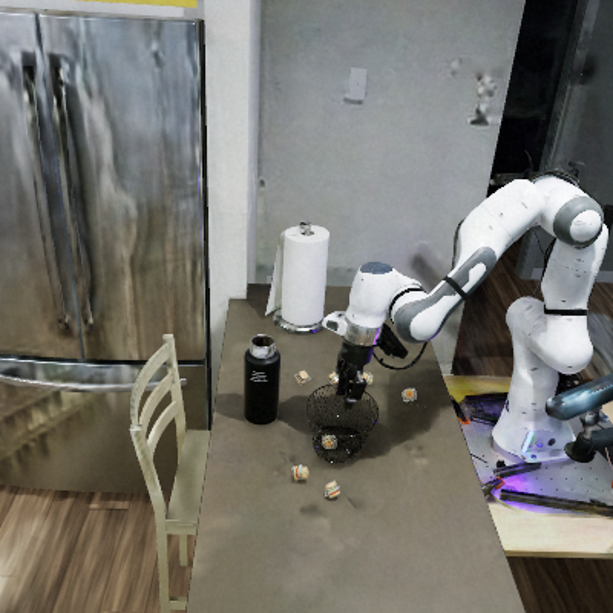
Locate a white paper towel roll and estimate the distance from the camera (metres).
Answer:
[298, 281], 2.024 metres

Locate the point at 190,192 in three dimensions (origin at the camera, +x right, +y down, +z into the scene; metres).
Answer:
(-0.347, -0.343, 2.034)

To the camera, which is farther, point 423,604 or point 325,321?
point 325,321

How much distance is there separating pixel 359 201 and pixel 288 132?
0.415 metres

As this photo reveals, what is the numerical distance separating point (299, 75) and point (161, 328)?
3.654ft

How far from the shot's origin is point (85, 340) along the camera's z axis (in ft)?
7.445

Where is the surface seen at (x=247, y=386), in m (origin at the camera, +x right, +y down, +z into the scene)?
(-0.145, 0.201, 1.663)

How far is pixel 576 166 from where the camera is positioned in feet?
6.512

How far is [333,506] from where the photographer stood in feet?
4.861

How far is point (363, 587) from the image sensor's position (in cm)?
130.2

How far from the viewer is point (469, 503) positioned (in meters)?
1.508

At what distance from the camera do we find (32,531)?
251.7cm

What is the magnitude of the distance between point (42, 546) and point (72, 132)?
59.24 inches

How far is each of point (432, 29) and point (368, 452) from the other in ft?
5.483

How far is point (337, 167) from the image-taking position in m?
2.769

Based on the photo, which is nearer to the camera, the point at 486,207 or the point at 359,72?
the point at 486,207

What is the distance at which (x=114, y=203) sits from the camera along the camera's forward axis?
203.1 centimetres

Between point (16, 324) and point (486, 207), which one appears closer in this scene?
point (486, 207)
